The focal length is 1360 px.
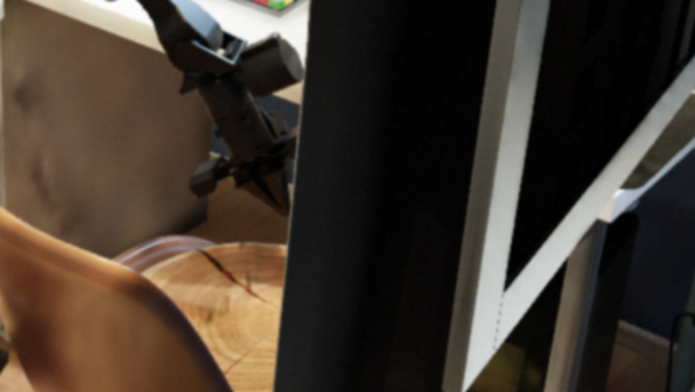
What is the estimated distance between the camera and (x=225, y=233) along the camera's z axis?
9.511ft

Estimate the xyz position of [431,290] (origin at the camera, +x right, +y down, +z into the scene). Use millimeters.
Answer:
(60, 67, 973)

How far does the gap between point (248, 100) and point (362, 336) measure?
0.79 metres

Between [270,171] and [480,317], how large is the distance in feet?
2.84

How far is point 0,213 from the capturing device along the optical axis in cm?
127.6

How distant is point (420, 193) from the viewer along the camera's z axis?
36.65 inches

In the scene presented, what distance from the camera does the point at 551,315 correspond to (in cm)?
198.0

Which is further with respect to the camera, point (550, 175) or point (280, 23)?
point (280, 23)

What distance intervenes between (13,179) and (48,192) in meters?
0.10

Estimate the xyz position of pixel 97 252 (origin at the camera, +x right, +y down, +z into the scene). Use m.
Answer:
(-0.485, 0.110, 2.639)

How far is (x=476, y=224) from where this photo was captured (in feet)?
2.71

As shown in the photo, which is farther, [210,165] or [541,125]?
[210,165]

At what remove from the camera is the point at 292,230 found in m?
0.74

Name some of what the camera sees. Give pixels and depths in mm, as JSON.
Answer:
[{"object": "brown chair", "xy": [74, 321], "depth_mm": 1335}]

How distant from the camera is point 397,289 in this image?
96.7 cm

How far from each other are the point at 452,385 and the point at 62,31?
1596mm

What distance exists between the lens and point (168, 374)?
4.433 ft

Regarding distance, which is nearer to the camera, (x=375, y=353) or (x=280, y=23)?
(x=375, y=353)
